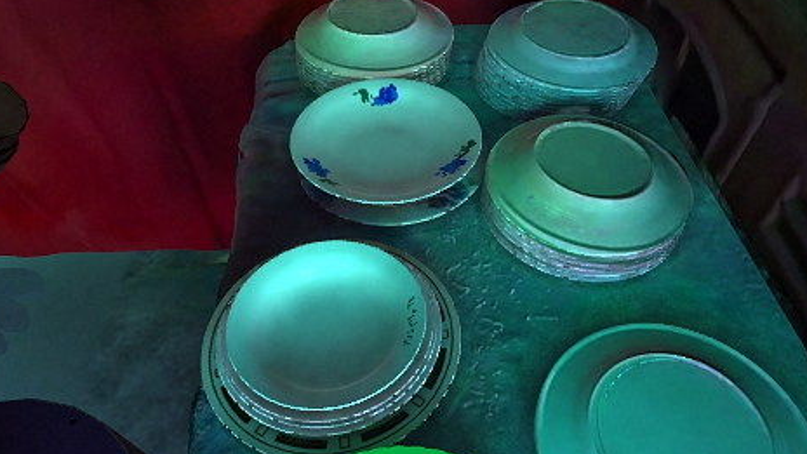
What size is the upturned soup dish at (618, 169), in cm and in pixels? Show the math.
Actual size ≈ 24.1 cm
Edge pixels: (487, 185), (692, 185)
Size in the image = 692 - 487 = 205 px
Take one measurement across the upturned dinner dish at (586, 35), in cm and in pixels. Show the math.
Actual size ≈ 23.5 cm
Edge pixels: (488, 45), (655, 45)
Size in the image = 655 - 488 = 167 px
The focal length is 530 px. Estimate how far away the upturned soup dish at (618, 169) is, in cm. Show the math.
Depth = focal length · actual size / size in the image = 530 · 24.1 / 205 = 62.3 cm
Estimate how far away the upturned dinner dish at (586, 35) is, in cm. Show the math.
Depth = focal length · actual size / size in the image = 530 · 23.5 / 167 = 74.6 cm
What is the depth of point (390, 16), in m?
0.778
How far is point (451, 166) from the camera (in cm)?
64.5
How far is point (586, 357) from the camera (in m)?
0.513
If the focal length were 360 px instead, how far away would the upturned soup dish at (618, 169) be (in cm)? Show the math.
Depth = focal length · actual size / size in the image = 360 · 24.1 / 205 = 42.3 cm
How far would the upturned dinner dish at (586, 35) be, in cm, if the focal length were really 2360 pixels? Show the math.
Depth = focal length · actual size / size in the image = 2360 · 23.5 / 167 = 332.1 cm
